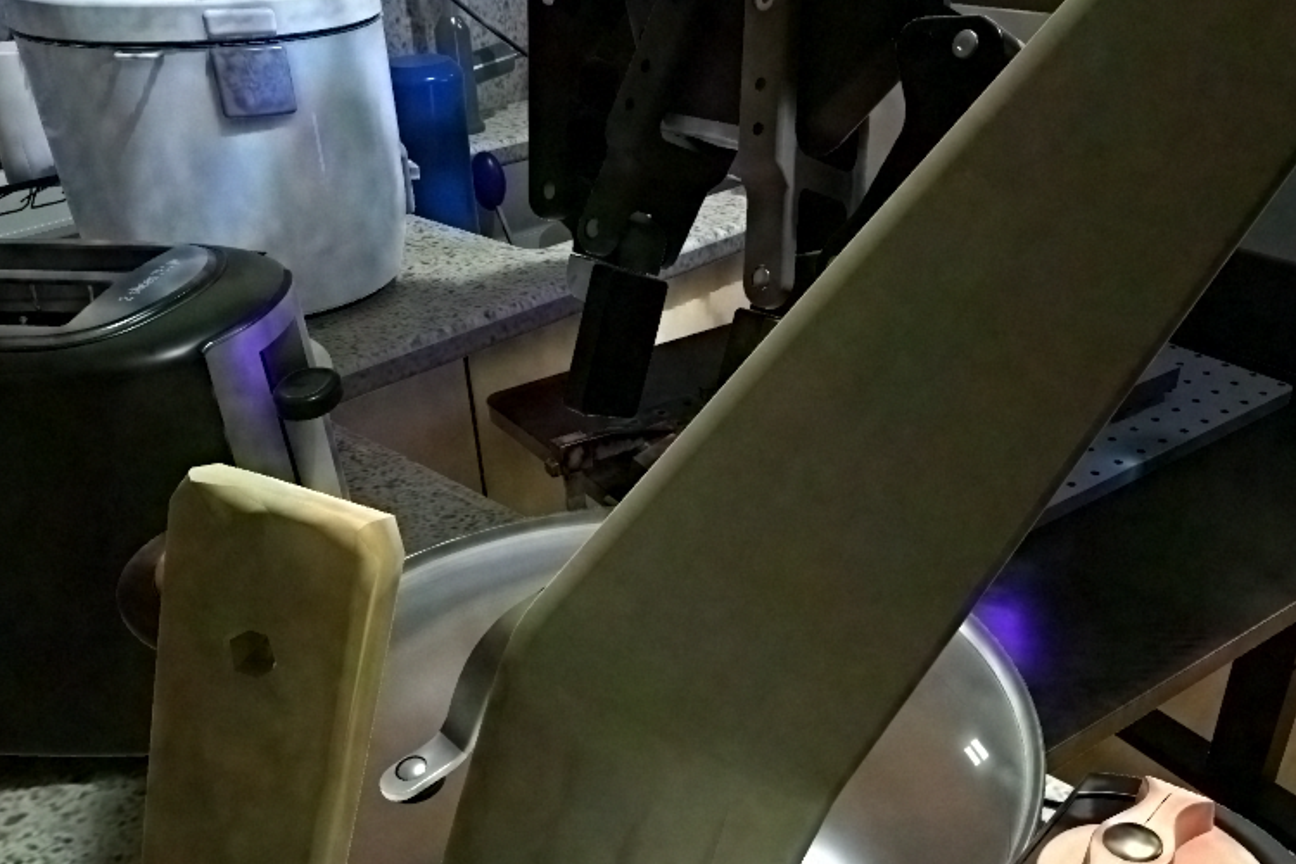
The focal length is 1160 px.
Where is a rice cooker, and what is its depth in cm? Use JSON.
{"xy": [156, 45], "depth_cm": 79.4}
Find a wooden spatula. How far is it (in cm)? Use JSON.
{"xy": [847, 536], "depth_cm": 12.2}
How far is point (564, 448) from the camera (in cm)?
81.7
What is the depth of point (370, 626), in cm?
12.8
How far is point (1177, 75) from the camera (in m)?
0.114
